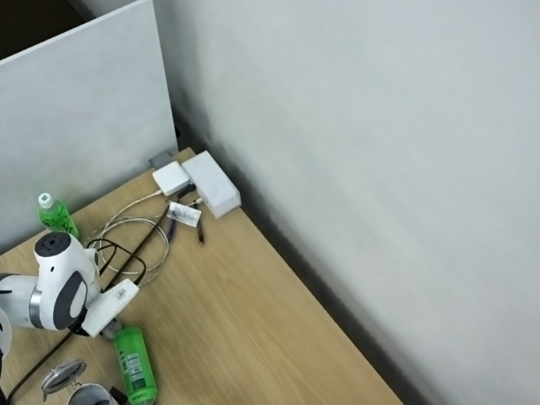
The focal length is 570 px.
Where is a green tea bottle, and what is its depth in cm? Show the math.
Pixel: (136, 378)
Opposite edges: (121, 371), (149, 364)
Size in pixels = √((149 - 121)² + (371 - 364)²) = 29 px
True size ≈ 6.4 cm
Distance = focal length · true size / size in pixels = 570 · 6.4 / 29 = 125.8 cm
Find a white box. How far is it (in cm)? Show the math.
Pixel: (207, 176)
Opposite edges: (192, 157), (231, 211)
Size in pixels = √((231 - 192)² + (211 - 157)²) = 67 px
True size ≈ 19.1 cm
Distance = focal length · true size / size in pixels = 570 · 19.1 / 67 = 162.5 cm
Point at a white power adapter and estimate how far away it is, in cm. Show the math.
Pixel: (169, 182)
Opposite edges: (158, 185), (184, 170)
Size in pixels = √((184 - 158)² + (185 - 170)²) = 30 px
True size ≈ 8.4 cm
Distance = focal length · true size / size in pixels = 570 · 8.4 / 30 = 159.6 cm
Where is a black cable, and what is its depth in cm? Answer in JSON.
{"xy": [34, 369], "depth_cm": 132.5}
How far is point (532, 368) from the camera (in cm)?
99.7
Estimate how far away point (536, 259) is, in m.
0.848
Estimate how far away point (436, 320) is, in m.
1.197
